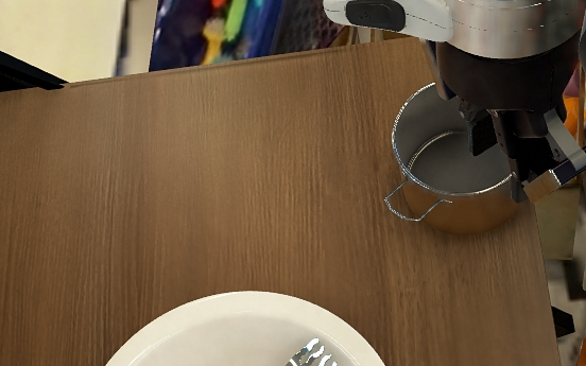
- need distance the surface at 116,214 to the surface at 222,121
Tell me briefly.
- The Euclidean distance from the surface at 116,214 to the surface at 222,121 measures 4.2 inches.
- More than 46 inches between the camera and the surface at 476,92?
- no
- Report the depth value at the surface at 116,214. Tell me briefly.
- Measured from the camera, the surface at 116,214 is 33.2 inches away.
